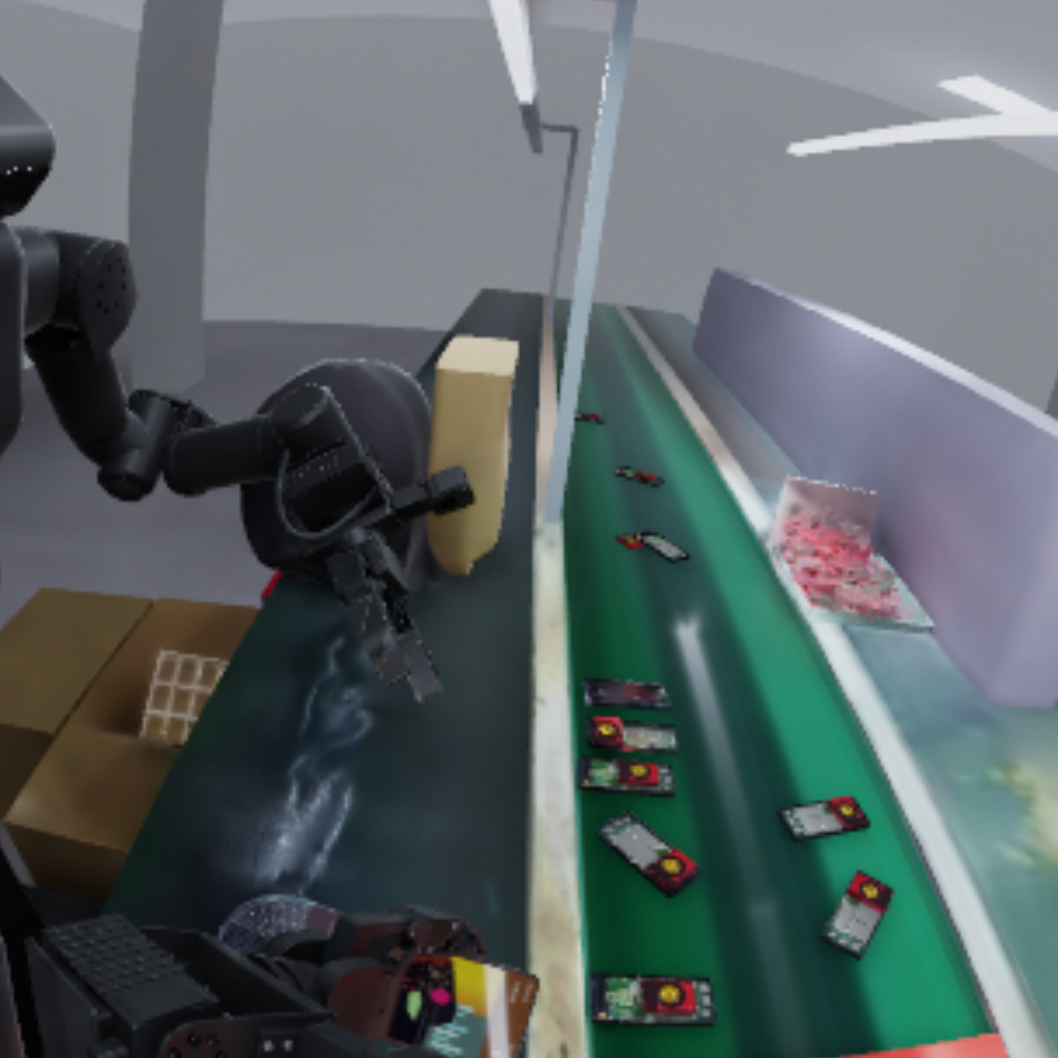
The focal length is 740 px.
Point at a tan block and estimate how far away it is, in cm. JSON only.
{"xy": [482, 405], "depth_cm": 96.9}
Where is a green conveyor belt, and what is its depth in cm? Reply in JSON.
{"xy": [760, 701], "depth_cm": 100.3}
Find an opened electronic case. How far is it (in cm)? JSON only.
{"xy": [861, 896], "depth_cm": 70.3}
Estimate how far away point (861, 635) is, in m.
1.185
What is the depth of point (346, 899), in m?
0.629
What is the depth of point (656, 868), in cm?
71.3
